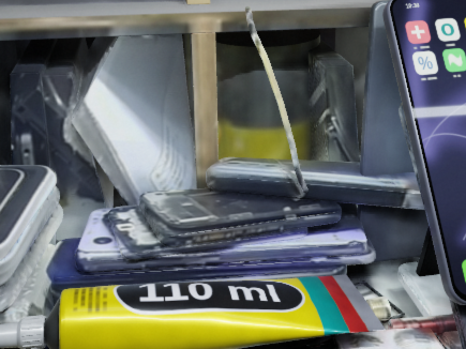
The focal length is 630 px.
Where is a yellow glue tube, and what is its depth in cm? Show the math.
Location: (176, 317)
Edge pixels: (44, 332), (368, 305)
Apparent span = √((368 - 44)² + (332 - 305)²) = 325 px
True span ≈ 14.9 cm
Distance from the camera = focal length × true span / apparent span = 630 × 14.9 / 325 = 28.9 cm
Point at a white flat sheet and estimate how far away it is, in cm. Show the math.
Location: (114, 124)
Edge pixels: (74, 125), (190, 113)
Apparent span = √((190 - 74)² + (125 - 113)²) = 117 px
True span ≈ 6.7 cm
Distance from the camera = focal length × true span / apparent span = 630 × 6.7 / 117 = 36.1 cm
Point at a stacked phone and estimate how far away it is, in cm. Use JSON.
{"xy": [95, 251], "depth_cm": 33.7}
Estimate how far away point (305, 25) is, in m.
0.369
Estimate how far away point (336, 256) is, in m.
0.351
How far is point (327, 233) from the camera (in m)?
0.357
